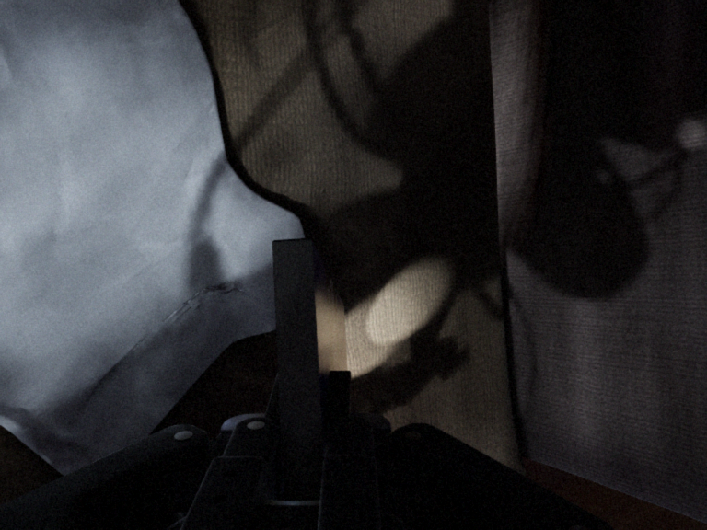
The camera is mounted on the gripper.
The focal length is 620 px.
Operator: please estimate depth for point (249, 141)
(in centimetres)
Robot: roughly 44.2 cm
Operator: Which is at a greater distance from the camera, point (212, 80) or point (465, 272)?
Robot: point (465, 272)
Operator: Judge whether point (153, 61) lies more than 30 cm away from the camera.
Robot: yes
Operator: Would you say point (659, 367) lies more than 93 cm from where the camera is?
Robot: no
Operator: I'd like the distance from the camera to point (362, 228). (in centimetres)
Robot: roughly 48.8 cm
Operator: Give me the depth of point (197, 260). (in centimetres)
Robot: roughly 41.2 cm
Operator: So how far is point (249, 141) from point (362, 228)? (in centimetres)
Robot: roughly 11.1 cm
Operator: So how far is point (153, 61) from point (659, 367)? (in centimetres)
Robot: roughly 43.8 cm
